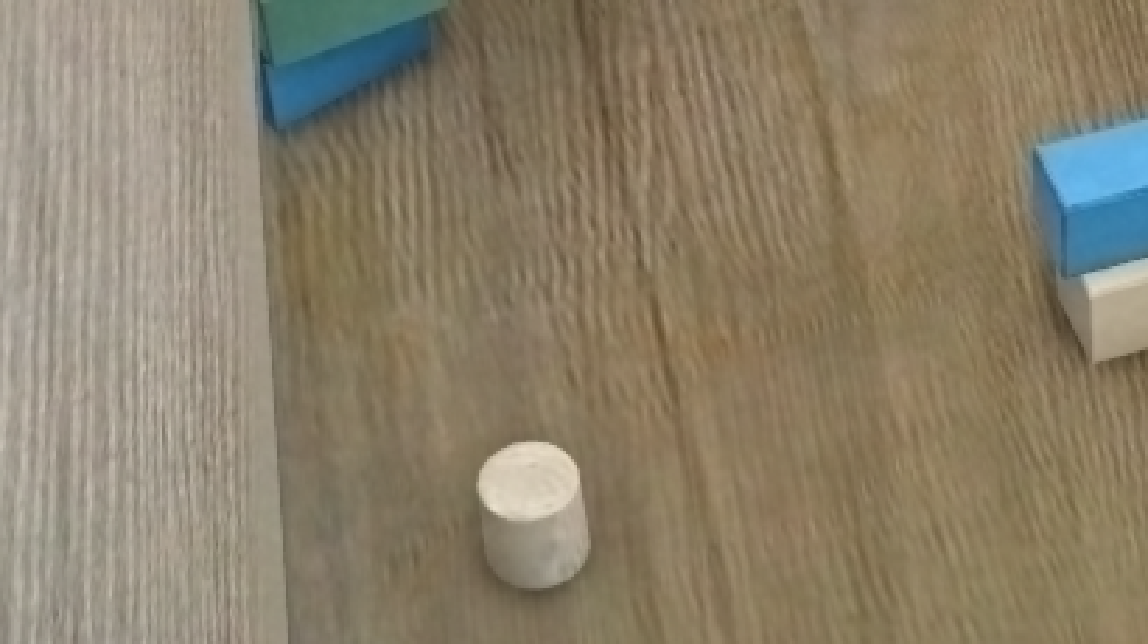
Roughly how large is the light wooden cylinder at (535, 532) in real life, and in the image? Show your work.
Actual size ≈ 4.1 cm
Opposite edges: (522, 442), (543, 587)
Size in the image = √((543 - 522)² + (587 - 442)²) = 147 px
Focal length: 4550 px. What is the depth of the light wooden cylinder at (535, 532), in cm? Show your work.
Distance = focal length × actual size / size in the image = 4550 × 4.1 / 147 = 126.9 cm
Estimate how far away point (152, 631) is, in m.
1.125
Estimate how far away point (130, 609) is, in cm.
113.1
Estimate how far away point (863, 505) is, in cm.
131.6
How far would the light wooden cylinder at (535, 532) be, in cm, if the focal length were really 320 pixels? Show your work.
Distance = focal length × actual size / size in the image = 320 × 4.1 / 147 = 8.9 cm
